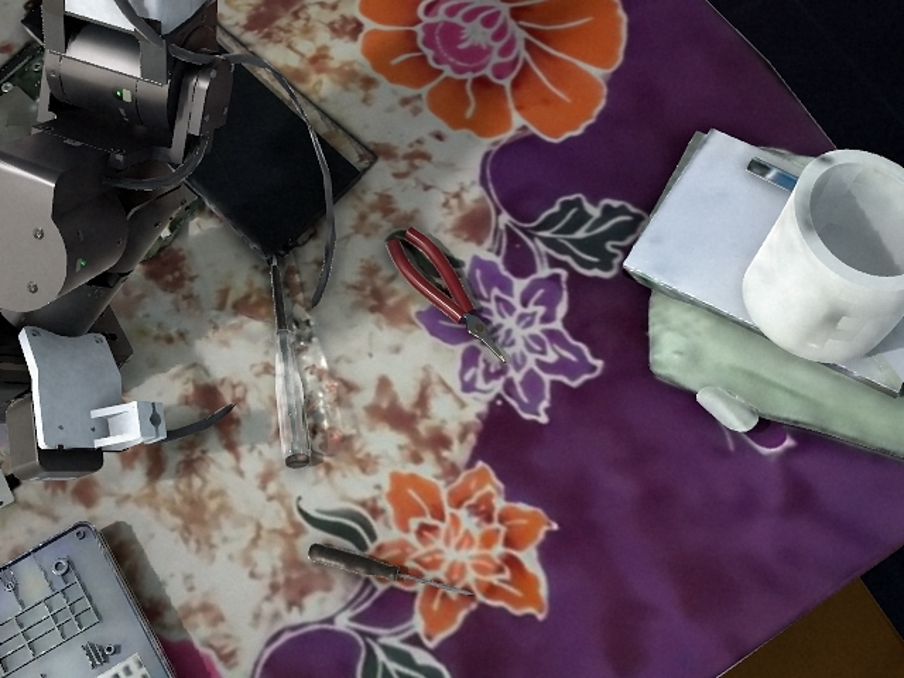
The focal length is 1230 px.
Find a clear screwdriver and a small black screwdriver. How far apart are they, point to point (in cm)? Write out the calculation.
Clear screwdriver: at (293, 418), depth ~ 70.9 cm
Small black screwdriver: at (366, 565), depth ~ 68.1 cm
Gap in the image plane ~ 9.1 cm
Depth gap = 70.9 - 68.1 = 2.8 cm
Total distance = sqrt(gap in the image plane**2 + depth gap**2) = sqrt(9.1**2 + 2.8**2) = 9.5 cm
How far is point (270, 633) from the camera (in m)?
0.676
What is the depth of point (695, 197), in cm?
75.9
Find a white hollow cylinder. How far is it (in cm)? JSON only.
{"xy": [832, 238], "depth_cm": 72.0}
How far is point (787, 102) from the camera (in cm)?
81.2
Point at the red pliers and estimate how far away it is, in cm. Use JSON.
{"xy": [466, 310], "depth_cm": 74.1}
